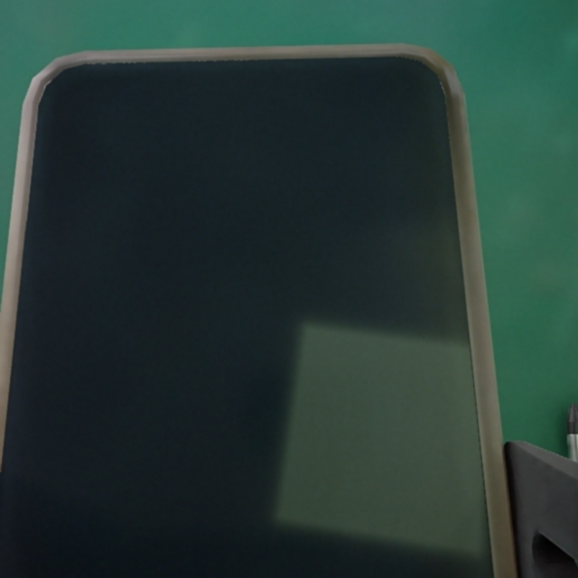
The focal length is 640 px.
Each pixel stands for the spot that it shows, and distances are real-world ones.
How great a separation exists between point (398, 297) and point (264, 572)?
4.6 centimetres

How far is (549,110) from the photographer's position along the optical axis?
0.760 feet

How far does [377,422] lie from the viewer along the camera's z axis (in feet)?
0.320

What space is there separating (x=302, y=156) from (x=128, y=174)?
0.030m

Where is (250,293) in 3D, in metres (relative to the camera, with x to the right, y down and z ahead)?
(-0.006, 0.001, 0.104)

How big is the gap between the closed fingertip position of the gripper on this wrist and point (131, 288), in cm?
3.7

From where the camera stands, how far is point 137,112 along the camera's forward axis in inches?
4.45

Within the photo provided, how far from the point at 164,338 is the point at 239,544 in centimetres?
3.3

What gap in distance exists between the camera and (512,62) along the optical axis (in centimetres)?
23.7

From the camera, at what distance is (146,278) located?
105 millimetres

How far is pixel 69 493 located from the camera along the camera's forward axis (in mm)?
97

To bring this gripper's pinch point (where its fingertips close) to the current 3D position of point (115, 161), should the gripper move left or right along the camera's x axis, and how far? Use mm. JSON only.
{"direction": "left", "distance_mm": 23}

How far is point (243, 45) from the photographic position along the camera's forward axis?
23.9cm

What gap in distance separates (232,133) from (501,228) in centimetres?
13.7

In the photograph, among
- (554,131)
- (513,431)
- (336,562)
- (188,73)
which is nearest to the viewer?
(336,562)

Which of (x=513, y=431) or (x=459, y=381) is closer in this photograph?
(x=459, y=381)

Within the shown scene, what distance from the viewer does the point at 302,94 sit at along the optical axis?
112 millimetres

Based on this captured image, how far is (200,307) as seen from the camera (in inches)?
4.08

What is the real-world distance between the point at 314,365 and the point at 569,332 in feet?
0.464

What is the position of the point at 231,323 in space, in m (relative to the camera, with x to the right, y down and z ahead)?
(-0.009, 0.006, 0.103)

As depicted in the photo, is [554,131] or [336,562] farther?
[554,131]

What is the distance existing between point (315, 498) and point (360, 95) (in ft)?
0.221

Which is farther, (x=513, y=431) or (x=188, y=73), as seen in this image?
(x=513, y=431)

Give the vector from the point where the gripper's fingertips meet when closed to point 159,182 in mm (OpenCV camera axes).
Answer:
(-15, -50, 6)

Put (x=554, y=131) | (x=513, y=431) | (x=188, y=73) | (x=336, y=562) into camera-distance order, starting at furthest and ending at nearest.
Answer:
(x=554, y=131) → (x=513, y=431) → (x=188, y=73) → (x=336, y=562)

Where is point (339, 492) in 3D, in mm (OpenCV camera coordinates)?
(7, 30, 95)
